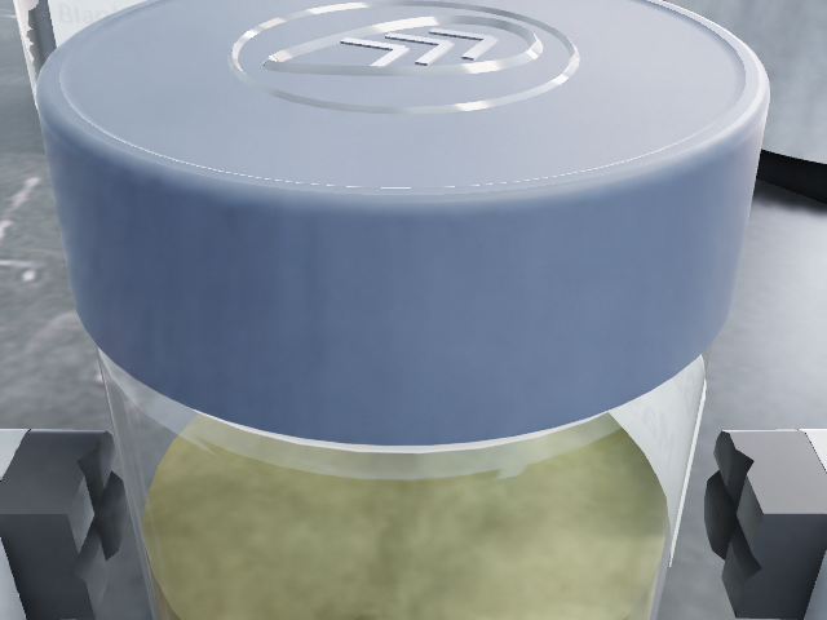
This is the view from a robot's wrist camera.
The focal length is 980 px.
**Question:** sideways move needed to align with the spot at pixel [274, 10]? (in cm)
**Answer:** left by 2.0

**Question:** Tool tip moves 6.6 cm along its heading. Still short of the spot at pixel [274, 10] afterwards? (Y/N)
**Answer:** N

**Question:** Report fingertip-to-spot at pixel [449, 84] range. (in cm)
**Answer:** 5.0

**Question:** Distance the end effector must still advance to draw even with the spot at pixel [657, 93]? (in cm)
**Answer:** 0.6

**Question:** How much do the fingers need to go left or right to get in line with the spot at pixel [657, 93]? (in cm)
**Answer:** right by 2.7

